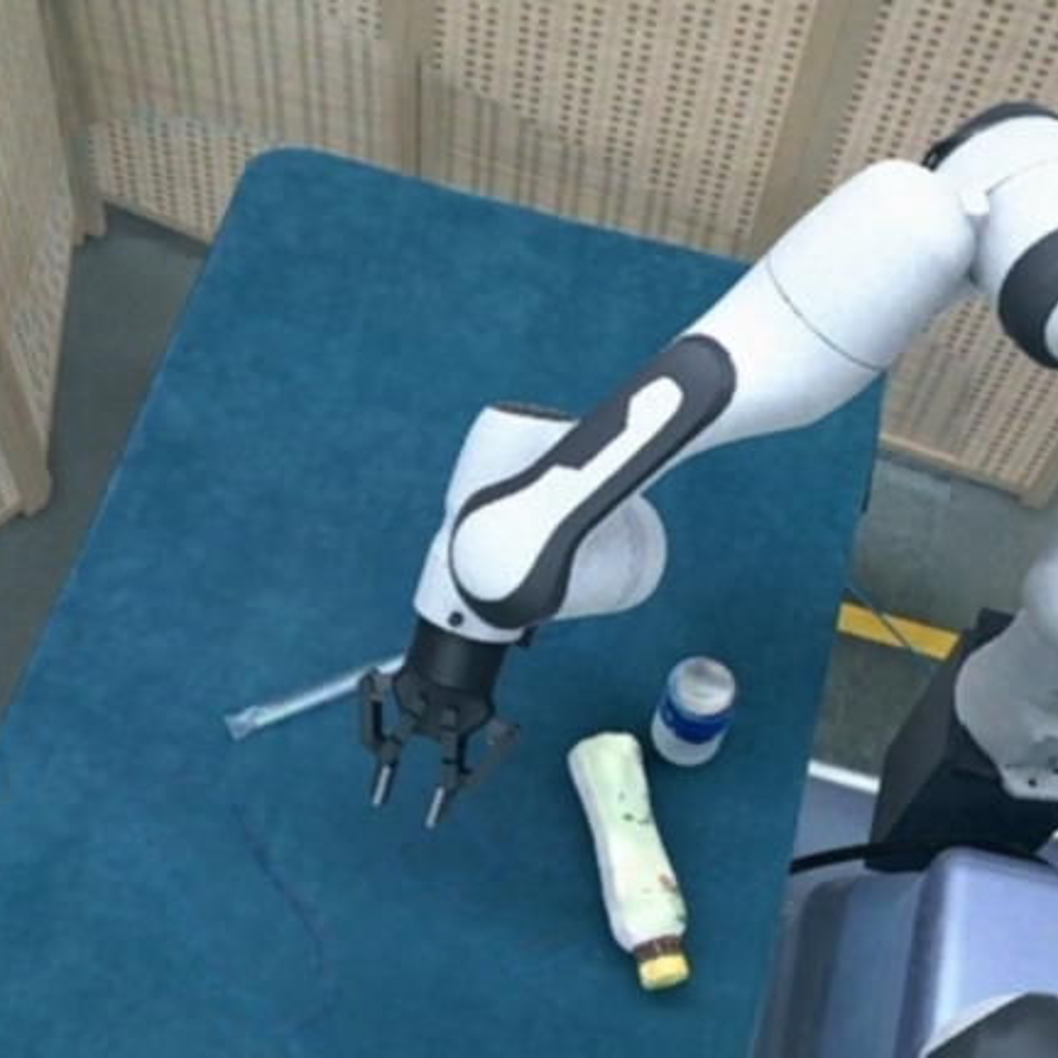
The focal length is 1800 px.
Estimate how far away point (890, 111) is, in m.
2.10
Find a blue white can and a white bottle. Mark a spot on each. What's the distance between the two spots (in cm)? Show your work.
Blue white can: pixel (686, 691), depth ≈ 156.0 cm
White bottle: pixel (645, 863), depth ≈ 153.5 cm
Difference in the image plane ≈ 14.8 cm
Depth difference = 156.0 - 153.5 = 2.5 cm
Total distance = √(difference in the image plane² + depth difference²) = √(14.8² + 2.5²) = 15.0 cm
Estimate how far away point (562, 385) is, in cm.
183.1
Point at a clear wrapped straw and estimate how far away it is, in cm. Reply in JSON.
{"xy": [238, 723], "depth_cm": 162.1}
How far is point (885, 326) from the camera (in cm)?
115.6
